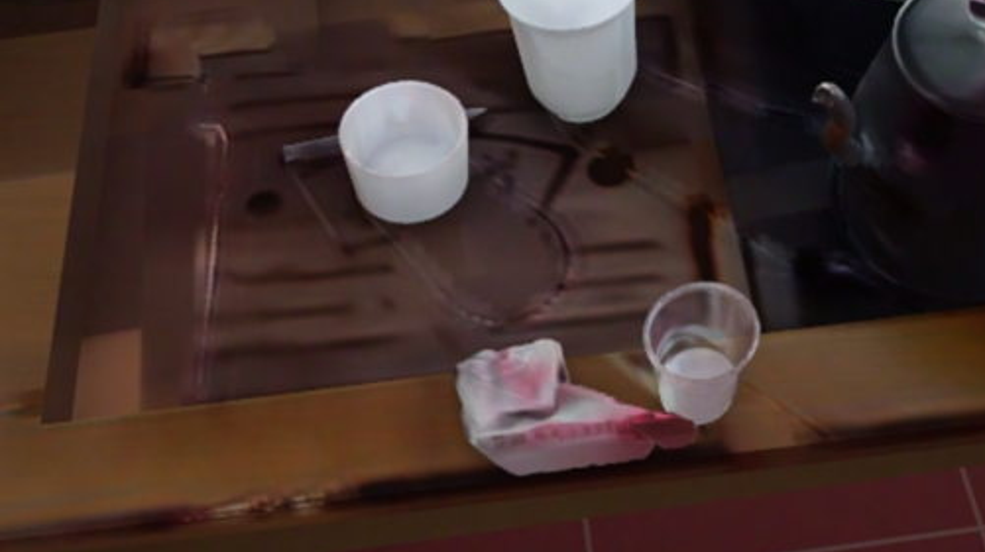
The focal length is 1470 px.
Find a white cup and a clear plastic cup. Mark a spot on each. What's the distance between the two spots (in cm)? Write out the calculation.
White cup: at (421, 122), depth: about 94.8 cm
Clear plastic cup: at (687, 336), depth: about 77.8 cm
Difference across the image: about 19.8 cm
Depth difference = 94.8 - 77.8 = 17.0 cm
Distance = sqrt(difference across the image^2 + depth difference^2) = sqrt(19.8^2 + 17.0^2) = 26.1 cm
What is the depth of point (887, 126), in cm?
82.0
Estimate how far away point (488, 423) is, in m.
0.74
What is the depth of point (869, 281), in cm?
87.0
